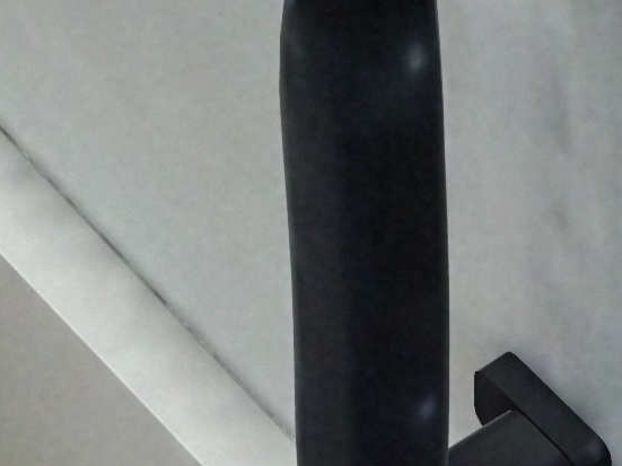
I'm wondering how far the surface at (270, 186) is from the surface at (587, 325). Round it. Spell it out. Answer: Twelve centimetres
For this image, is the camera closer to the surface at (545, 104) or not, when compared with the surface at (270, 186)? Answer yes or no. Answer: Yes
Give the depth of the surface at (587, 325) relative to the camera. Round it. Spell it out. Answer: Eighty-seven centimetres
